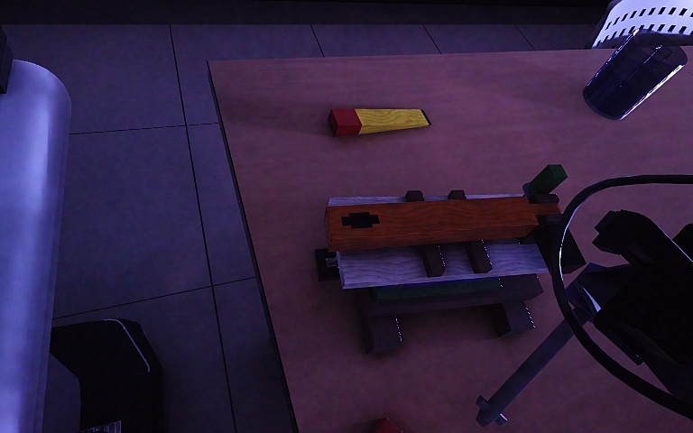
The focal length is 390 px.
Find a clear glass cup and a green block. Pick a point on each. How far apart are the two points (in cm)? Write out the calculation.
Clear glass cup: at (621, 89), depth ≈ 54.4 cm
Green block: at (537, 185), depth ≈ 30.8 cm
Gap in the image plane ≈ 27.7 cm
Depth gap = 54.4 - 30.8 = 23.6 cm
Total distance = √(gap in the image plane² + depth gap²) = √(27.7² + 23.6²) = 36.4 cm
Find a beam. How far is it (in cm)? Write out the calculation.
Pixel: (464, 216)
Opposite edges: (441, 200), (444, 242)
Size in pixels = √((444 - 441)² + (242 - 200)²) = 42 px
True size ≈ 3.1 cm
Depth = focal length · true size / size in pixels = 390 · 3.1 / 42 = 28.8 cm
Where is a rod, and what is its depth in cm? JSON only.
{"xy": [522, 380], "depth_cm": 24.3}
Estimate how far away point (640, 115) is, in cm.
60.6
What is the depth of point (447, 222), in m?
0.281
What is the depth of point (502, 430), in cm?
31.7
